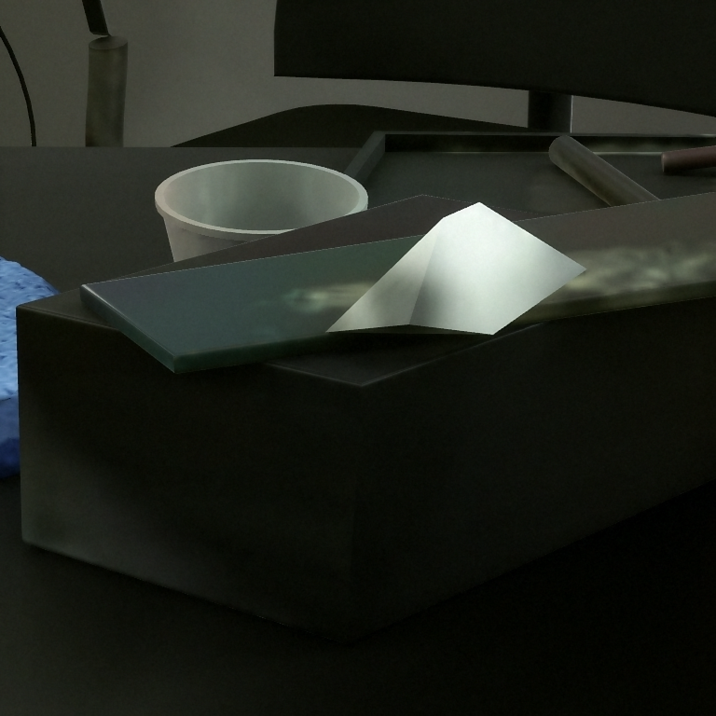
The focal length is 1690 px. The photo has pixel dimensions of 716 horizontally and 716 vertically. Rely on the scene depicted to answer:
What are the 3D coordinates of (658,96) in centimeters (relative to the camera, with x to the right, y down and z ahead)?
(24.5, -21.3, 138.0)

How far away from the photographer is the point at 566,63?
1416 mm

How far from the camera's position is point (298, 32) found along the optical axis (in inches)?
58.08

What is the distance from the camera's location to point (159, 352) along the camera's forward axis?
1.150 feet

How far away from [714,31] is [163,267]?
3.346 ft

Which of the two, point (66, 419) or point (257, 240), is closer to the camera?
point (66, 419)

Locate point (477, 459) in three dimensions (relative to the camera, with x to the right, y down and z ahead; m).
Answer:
(0.026, 0.022, 0.371)

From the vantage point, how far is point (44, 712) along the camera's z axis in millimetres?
347

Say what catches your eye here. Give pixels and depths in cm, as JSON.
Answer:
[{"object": "grey pen", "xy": [580, 159], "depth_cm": 63.0}, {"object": "dark reddish-brown pen", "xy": [701, 158], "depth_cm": 64.4}, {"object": "white angular block", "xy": [448, 274], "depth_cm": 34.5}]

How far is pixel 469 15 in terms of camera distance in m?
1.439

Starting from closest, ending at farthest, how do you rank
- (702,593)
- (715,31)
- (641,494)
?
(702,593) < (641,494) < (715,31)

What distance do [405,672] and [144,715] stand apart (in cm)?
5.5

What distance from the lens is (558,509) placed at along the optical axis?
0.395 m

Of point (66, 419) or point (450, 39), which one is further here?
point (450, 39)

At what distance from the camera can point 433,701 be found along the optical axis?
0.348 meters

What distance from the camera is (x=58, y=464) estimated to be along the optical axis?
393mm

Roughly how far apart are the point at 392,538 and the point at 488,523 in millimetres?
28

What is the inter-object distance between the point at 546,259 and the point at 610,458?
5.7 cm
